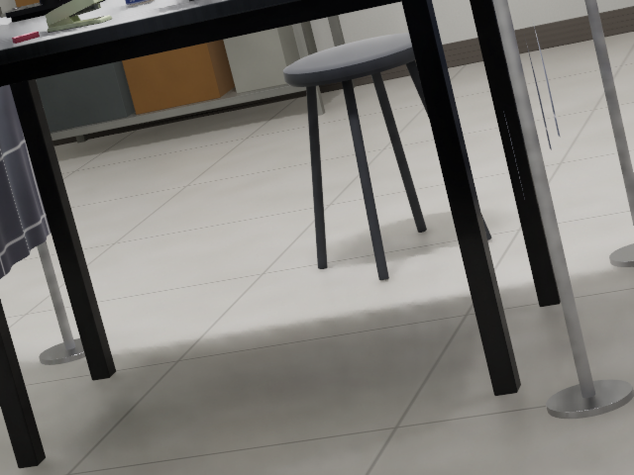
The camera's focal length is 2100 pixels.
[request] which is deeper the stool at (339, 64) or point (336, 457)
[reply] the stool at (339, 64)
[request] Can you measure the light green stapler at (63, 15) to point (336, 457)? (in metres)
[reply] 0.88 metres
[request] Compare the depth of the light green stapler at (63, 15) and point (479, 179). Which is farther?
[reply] point (479, 179)
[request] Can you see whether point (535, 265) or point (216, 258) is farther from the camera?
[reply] point (216, 258)
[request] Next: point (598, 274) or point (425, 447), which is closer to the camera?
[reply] point (425, 447)
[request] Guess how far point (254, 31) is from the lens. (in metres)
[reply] 3.42 metres
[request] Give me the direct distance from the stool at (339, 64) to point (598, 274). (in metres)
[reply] 0.73 metres
